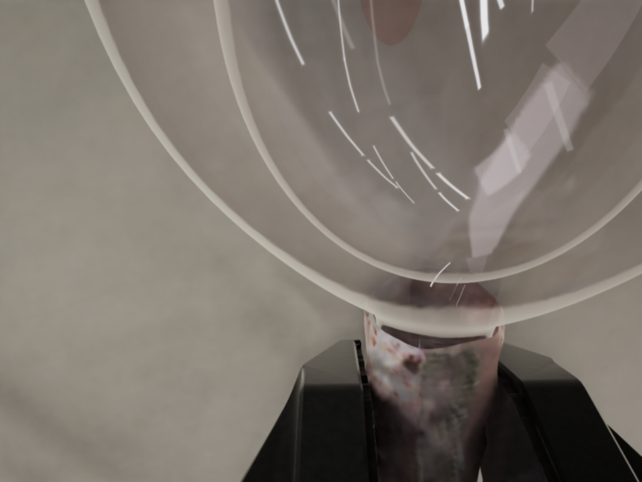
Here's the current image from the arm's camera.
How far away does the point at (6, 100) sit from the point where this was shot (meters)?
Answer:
The depth is 0.091 m.
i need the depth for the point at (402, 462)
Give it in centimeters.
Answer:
That's 7.9 cm.
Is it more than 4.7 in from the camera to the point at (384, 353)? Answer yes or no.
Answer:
No.
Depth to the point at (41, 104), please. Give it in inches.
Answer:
It's about 3.6 in away.
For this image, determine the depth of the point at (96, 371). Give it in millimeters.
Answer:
Around 117 mm.
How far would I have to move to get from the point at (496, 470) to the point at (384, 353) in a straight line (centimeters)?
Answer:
About 2.4 cm.
